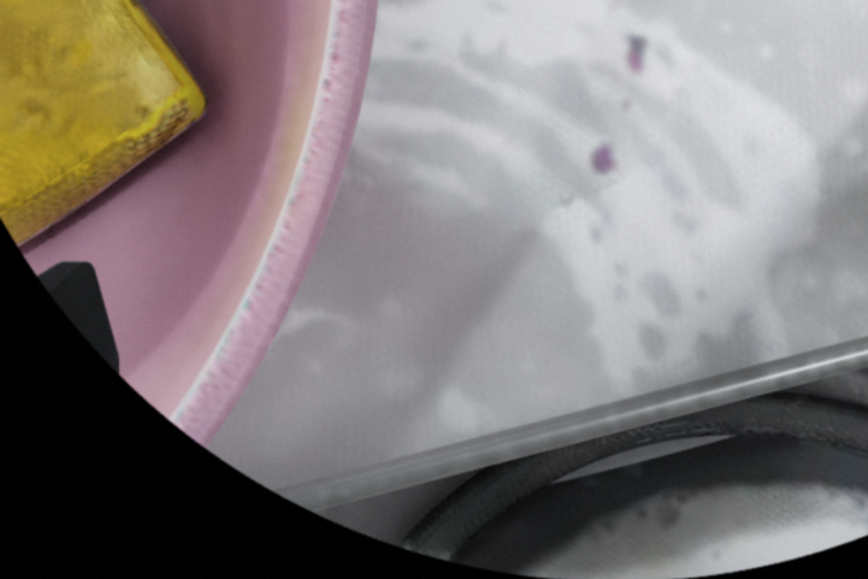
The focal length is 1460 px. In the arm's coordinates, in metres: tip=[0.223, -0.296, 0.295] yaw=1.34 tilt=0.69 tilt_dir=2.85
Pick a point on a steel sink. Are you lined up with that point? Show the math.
Steel sink: pixel (576, 429)
Where the gripper would land, going straight down: (549, 264)
Offset right in the picture ≈ 0.007 m
Offset up in the picture ≈ -0.039 m
Picture right, in the arm's axes = (cos(yaw), sin(yaw)) = (cos(1.34), sin(1.34)) = (0.229, 0.973)
Picture up, in the arm's axes = (-sin(yaw), cos(yaw)) = (-0.973, 0.229)
Move = offset right · picture right + offset up · picture up = 0.007 · (0.229, 0.973) + (-0.039) · (-0.973, 0.229) = (0.040, -0.002) m
Goal = tip + move = (0.223, -0.296) + (0.040, -0.002) = (0.263, -0.298) m
Distance to move = √(0.040² + (-0.002)²) = 0.040 m
Lined up (within 0.02 m)? 0.040 ≥ 0.02, so no
